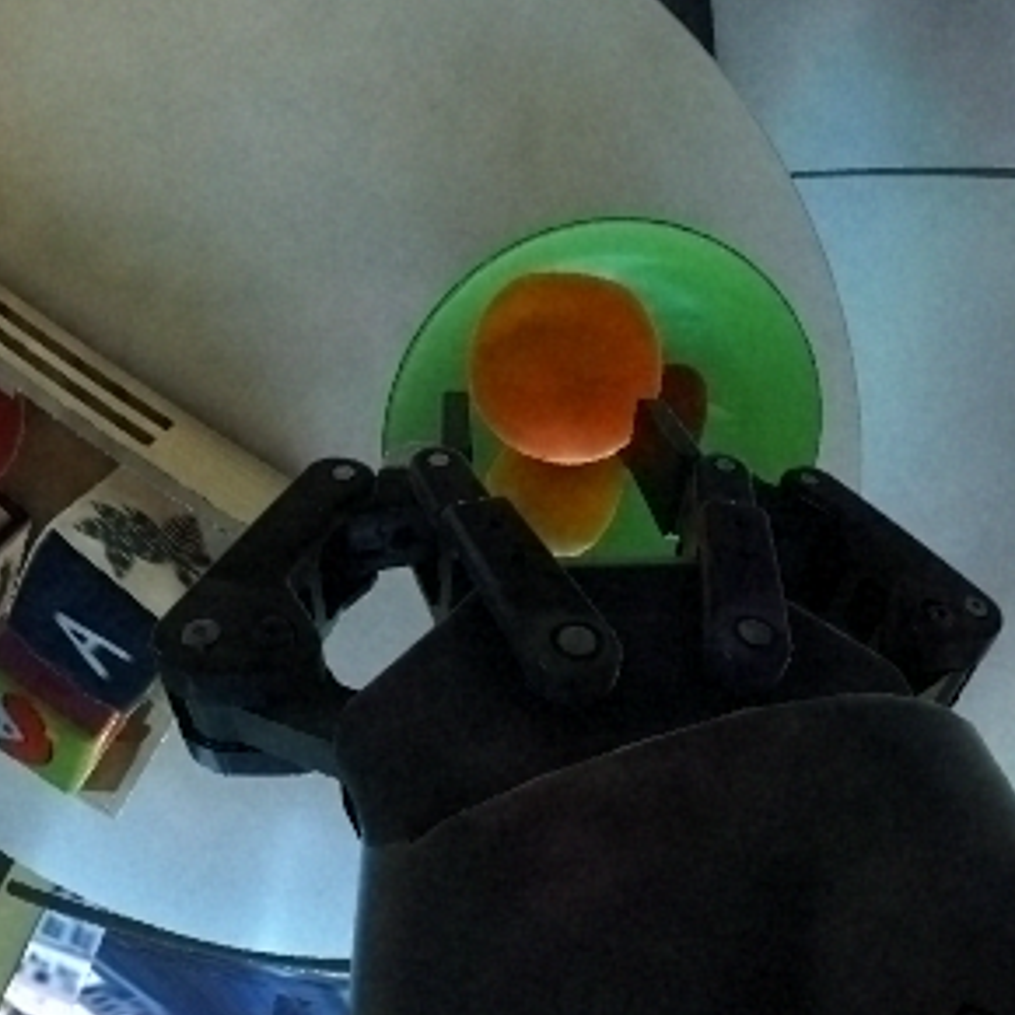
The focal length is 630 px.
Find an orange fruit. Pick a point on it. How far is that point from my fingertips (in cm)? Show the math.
Where the fingertips would meet: pixel (550, 424), depth ≈ 17.2 cm
Orange fruit: pixel (526, 365), depth ≈ 19.5 cm
Ahead = object depth - fingertip depth = 19.5 - 17.2 = 2.3 cm
Right of the fingertips ≈ -0.3 cm
Down from the fingertips ≈ -1.8 cm
Straight-line distance = √(ahead² + right² + down²) = √(2.3² + (-0.3)² + (-1.8)²) = 2.9 cm
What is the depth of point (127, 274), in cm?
26.9
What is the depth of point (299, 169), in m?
0.25
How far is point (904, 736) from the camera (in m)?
0.03
